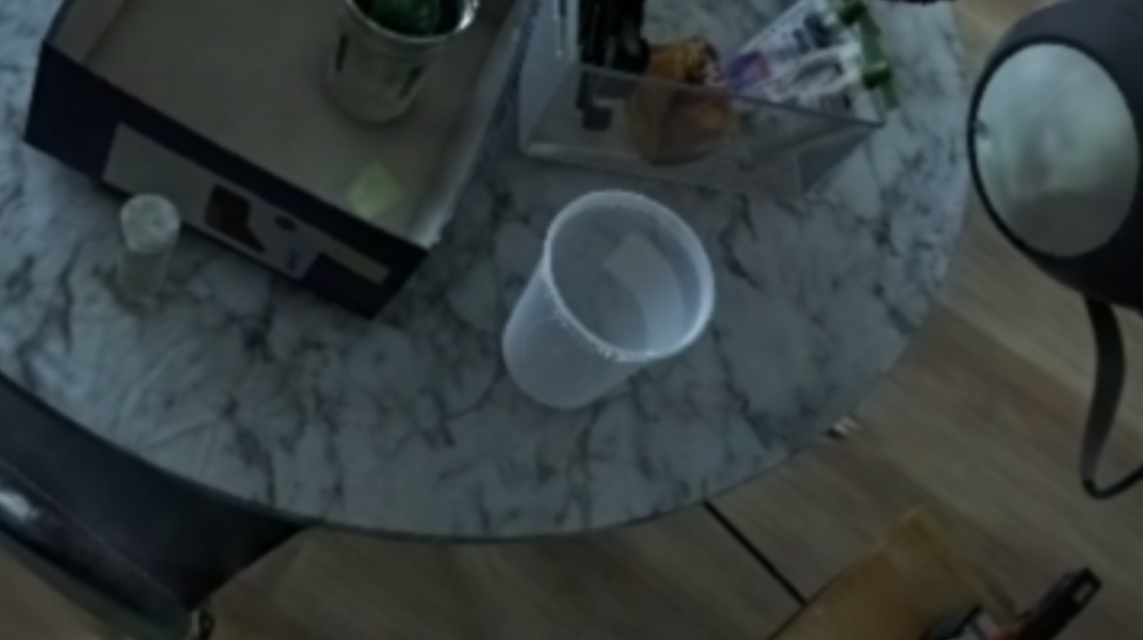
Could a parallel gripper set to 0.2 metres close around the plastic cup at (638, 312)?
Yes.

Say the depth of the clear storage container at (571, 100). Give it in m.
0.878

From the image, estimate how long the plastic cup at (638, 312) really is. Give it in m.
0.159

What's the z-distance of the plastic cup at (638, 312) from the camera, in m?
0.849

How far does the plastic cup at (638, 312) sit from the clear storage container at (571, 100), in m?
0.161

